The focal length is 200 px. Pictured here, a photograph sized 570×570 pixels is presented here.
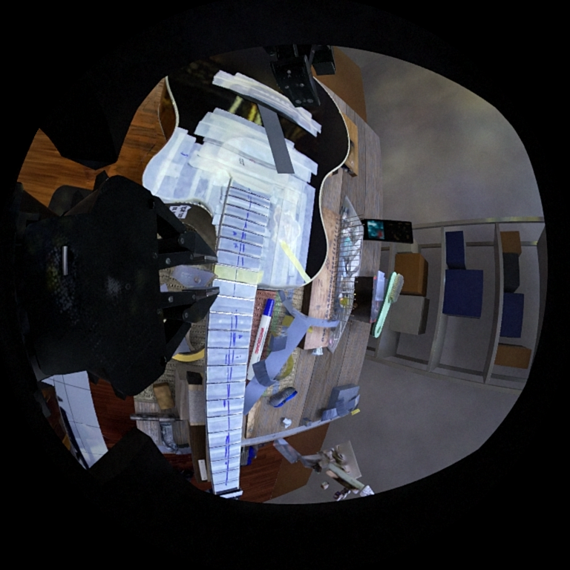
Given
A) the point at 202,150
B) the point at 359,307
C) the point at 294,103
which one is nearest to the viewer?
the point at 294,103

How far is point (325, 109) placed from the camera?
0.304 meters

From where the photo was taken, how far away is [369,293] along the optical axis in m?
0.440

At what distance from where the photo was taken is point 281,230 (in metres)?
0.254

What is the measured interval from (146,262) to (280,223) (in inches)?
7.95

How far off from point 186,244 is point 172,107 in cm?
22.6

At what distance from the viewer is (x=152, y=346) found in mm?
71

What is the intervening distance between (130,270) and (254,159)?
0.229m

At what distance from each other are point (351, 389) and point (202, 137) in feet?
2.055

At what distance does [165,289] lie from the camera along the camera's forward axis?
24.1cm

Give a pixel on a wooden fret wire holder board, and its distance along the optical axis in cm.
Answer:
[323,289], 40.4 cm

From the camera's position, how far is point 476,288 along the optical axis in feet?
2.727

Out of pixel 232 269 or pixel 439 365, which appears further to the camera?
pixel 439 365

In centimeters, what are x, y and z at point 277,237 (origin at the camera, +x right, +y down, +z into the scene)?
(-0.9, -6.0, 25.1)

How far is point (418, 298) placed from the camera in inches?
47.93

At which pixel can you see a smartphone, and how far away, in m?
(375, 231), 0.495 m

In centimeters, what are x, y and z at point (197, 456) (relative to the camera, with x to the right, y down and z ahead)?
(-13.3, 25.8, 20.5)

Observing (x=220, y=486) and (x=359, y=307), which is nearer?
(x=220, y=486)

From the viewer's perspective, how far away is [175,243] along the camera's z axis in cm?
10.8
